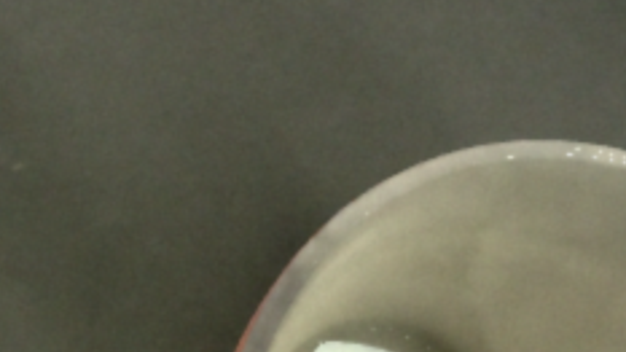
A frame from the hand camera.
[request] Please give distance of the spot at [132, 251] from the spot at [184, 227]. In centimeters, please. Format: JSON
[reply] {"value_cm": 1.4}
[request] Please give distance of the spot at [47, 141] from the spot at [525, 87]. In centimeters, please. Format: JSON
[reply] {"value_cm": 13.4}
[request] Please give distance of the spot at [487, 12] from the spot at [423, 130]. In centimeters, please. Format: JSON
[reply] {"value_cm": 4.3}
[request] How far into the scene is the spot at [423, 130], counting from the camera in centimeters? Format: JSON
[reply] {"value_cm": 21.0}
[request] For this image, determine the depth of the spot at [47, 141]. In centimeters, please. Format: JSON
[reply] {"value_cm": 19.0}
